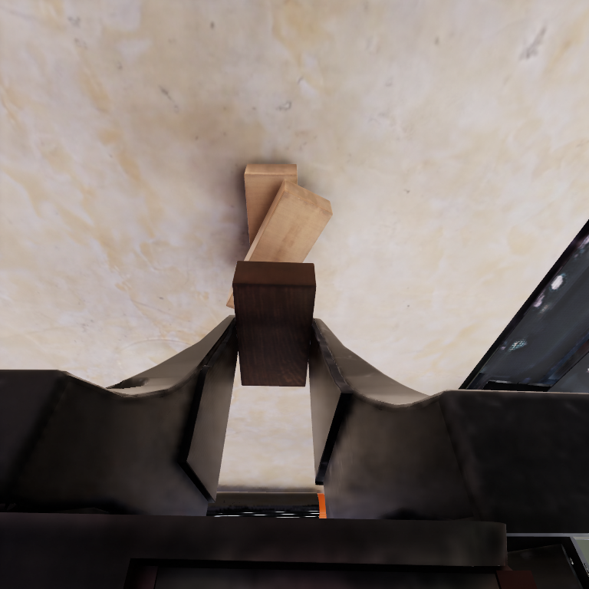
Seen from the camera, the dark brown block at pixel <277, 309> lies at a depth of 12.6 cm.
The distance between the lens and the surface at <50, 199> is 18.1 cm.
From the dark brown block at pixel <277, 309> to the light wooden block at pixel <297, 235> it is 5.0 cm.
